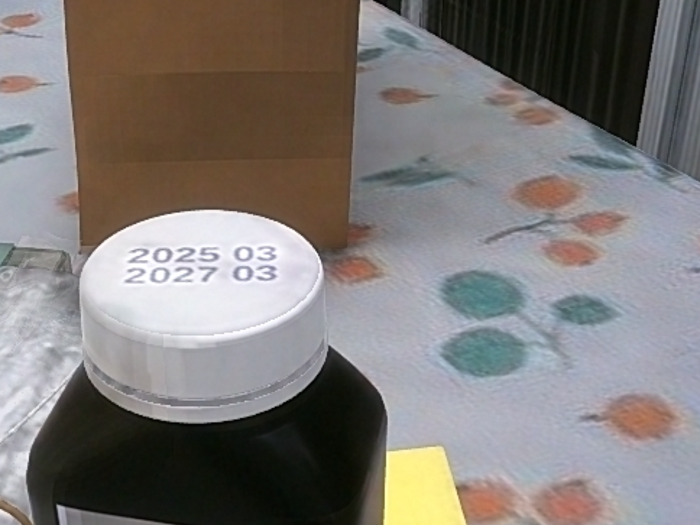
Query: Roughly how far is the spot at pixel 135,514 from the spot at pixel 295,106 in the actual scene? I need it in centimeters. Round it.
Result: 29 centimeters
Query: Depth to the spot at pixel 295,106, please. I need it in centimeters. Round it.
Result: 48 centimeters
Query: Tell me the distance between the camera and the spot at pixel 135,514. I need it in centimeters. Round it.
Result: 21 centimeters
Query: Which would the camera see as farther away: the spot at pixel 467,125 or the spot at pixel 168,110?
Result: the spot at pixel 467,125
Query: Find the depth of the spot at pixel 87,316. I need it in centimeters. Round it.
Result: 20 centimeters
